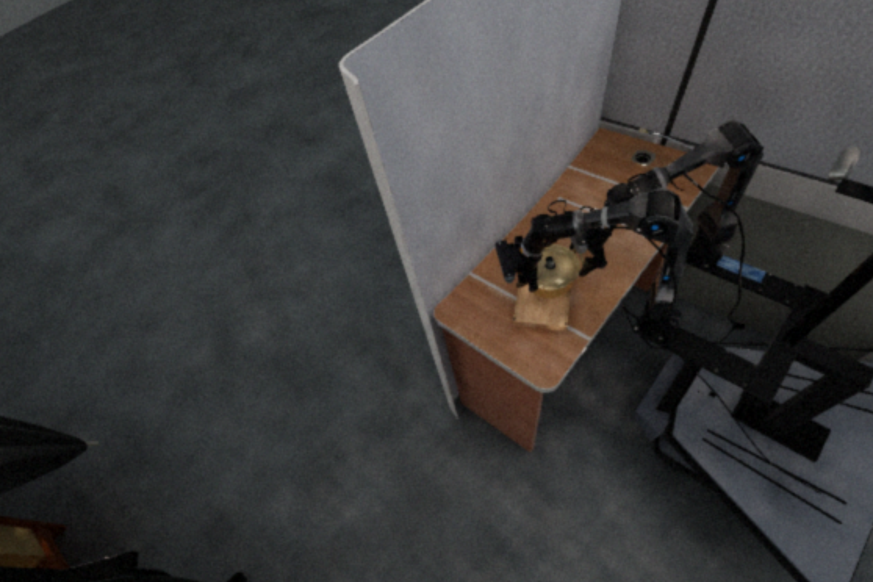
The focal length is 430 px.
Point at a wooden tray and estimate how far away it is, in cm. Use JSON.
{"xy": [556, 319], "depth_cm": 125.6}
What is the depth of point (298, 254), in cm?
262.3
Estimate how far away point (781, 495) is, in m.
1.343
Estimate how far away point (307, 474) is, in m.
1.929
